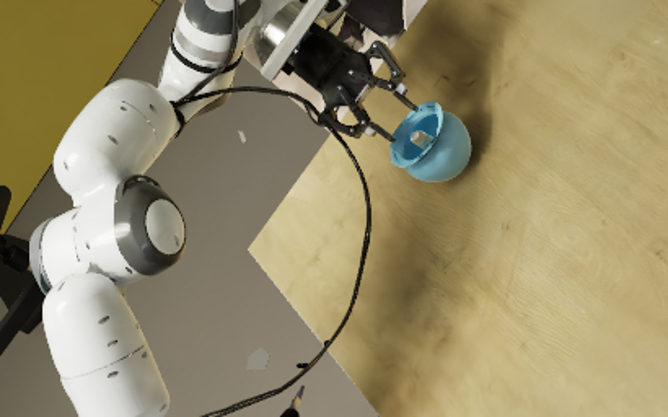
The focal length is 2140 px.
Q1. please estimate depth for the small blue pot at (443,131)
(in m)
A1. 2.85 m.

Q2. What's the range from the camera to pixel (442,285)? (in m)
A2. 2.79 m.

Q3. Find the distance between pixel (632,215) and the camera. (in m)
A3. 2.55 m.

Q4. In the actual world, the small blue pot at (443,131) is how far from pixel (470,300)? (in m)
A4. 0.25 m.

